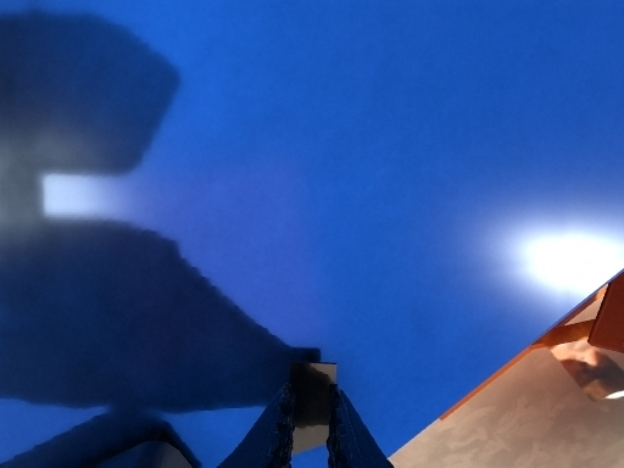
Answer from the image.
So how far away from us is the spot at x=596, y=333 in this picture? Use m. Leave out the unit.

0.548

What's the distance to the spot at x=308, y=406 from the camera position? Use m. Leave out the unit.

0.084

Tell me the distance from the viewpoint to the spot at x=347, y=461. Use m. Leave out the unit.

0.048

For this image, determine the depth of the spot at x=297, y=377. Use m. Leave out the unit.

0.082

